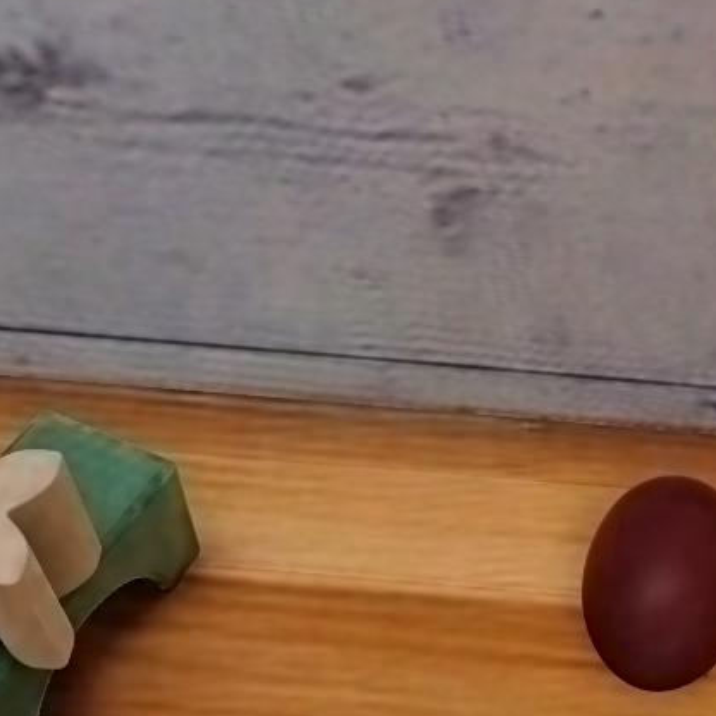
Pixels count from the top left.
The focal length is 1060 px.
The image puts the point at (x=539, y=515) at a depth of 8 inches.
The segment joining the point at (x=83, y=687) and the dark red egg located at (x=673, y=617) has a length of 4 inches.
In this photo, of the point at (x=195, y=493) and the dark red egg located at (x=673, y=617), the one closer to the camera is the dark red egg located at (x=673, y=617).
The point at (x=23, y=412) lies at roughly 10 inches from the camera.
